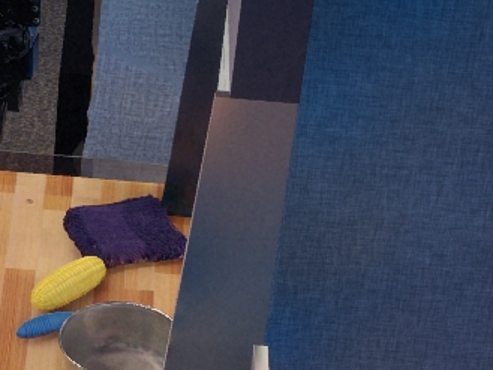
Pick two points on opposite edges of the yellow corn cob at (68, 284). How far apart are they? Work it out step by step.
Physical span ≈ 3.4 cm
Opposite edges: (60, 267), (76, 299)
Apparent span = √((76 - 60)² + (299 - 267)²) = 36 px
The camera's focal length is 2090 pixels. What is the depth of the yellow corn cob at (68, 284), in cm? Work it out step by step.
Distance = focal length · physical span / apparent span = 2090 · 3.4 / 36 = 197.4 cm
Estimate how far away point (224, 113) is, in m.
1.710
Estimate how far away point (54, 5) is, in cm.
357.7
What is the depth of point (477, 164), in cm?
226.5
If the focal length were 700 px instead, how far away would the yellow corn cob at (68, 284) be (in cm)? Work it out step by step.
Distance = focal length · physical span / apparent span = 700 · 3.4 / 36 = 66.1 cm
